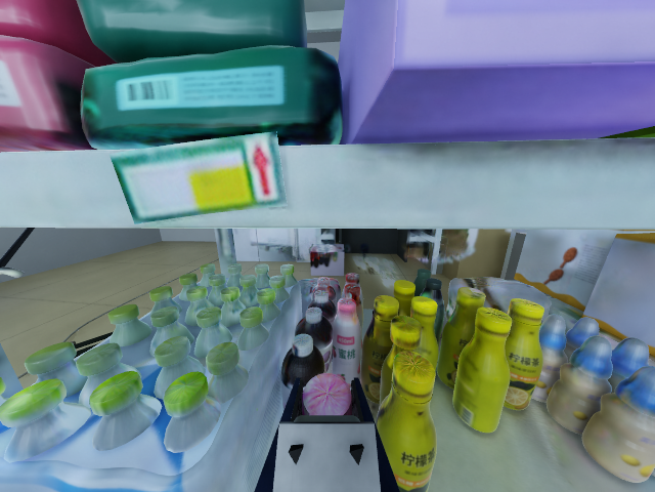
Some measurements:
depth reading for the yellow tea bottle at (483, 396) ... 30.9 cm
longest side of the yellow tea bottle at (483, 396) ... 21.0 cm
